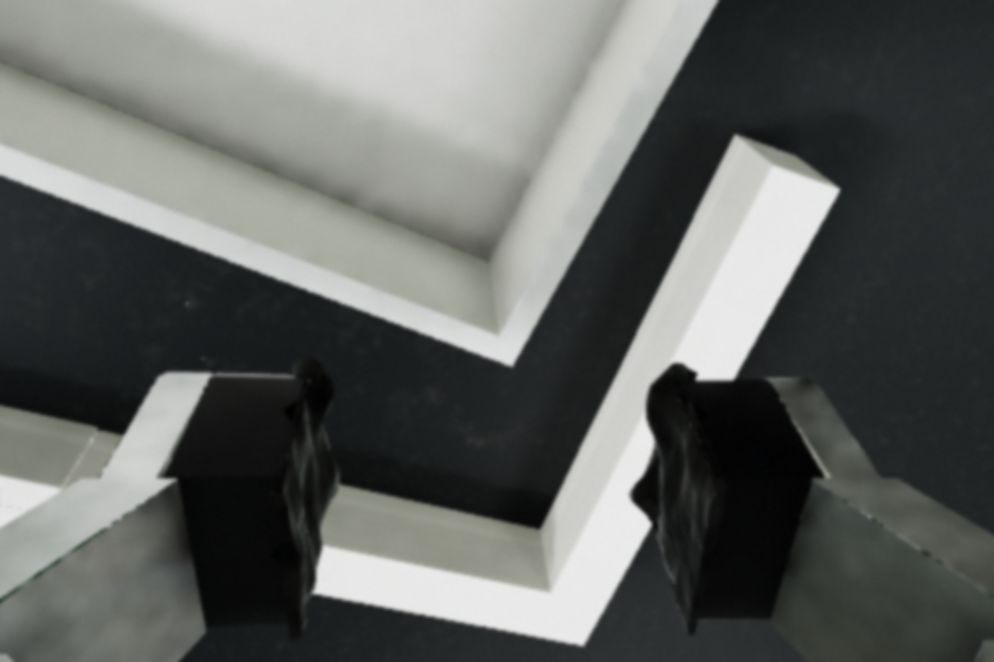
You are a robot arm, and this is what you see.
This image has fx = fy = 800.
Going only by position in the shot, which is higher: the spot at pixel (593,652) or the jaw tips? the jaw tips
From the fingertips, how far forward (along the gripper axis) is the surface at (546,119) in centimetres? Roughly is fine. 5
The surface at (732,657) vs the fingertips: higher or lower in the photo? lower
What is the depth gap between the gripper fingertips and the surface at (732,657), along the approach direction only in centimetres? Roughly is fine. 14
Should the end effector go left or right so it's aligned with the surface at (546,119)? right
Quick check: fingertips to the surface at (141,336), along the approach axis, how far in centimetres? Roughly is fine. 14
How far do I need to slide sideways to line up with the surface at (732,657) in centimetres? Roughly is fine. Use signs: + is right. +10
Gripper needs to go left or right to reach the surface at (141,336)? left
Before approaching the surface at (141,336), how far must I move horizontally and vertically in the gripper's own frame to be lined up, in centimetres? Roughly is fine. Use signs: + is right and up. [-10, -7]
